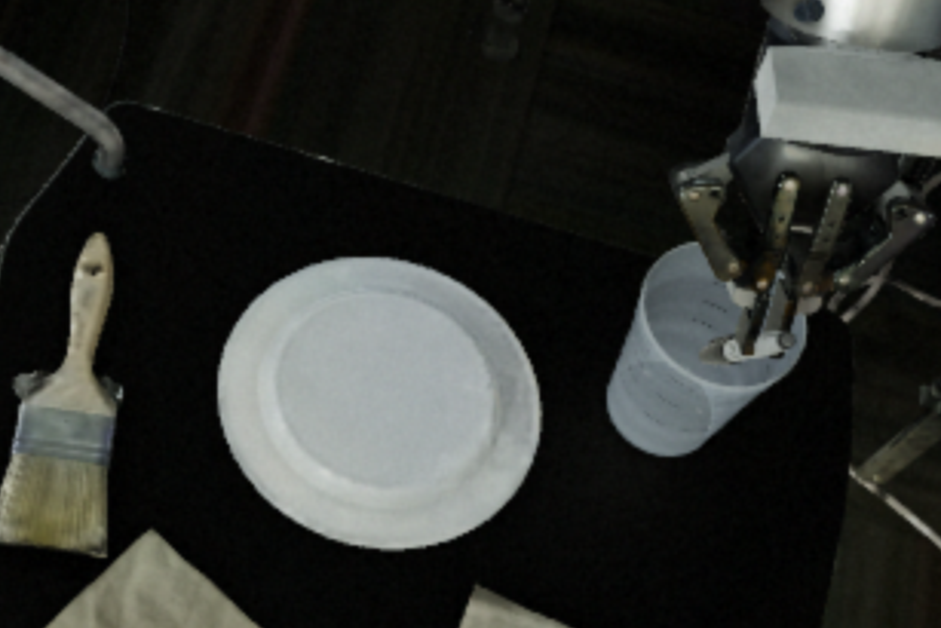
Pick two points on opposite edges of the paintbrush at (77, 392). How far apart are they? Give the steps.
True span ≈ 6.1 cm
Edge pixels: (15, 384), (122, 398)
Span in the image = sqrt((122 - 15)^2 + (398 - 384)^2) = 108 px
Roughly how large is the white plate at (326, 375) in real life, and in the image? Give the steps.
True span ≈ 19.1 cm
Edge pixels: (217, 402), (539, 402)
Span in the image = 539 - 217 = 322 px
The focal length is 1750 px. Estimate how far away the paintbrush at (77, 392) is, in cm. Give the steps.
Distance from the camera = focal length * true span / span in the image = 1750 * 6.1 / 108 = 98.8 cm
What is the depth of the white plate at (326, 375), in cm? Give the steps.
Distance from the camera = focal length * true span / span in the image = 1750 * 19.1 / 322 = 103.8 cm
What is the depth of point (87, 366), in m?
0.998
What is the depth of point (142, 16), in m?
2.011
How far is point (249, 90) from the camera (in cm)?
198.2
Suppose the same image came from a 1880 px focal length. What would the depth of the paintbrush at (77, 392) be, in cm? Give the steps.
Distance from the camera = focal length * true span / span in the image = 1880 * 6.1 / 108 = 106.2 cm
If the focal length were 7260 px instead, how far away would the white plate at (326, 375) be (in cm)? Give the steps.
Distance from the camera = focal length * true span / span in the image = 7260 * 19.1 / 322 = 430.6 cm
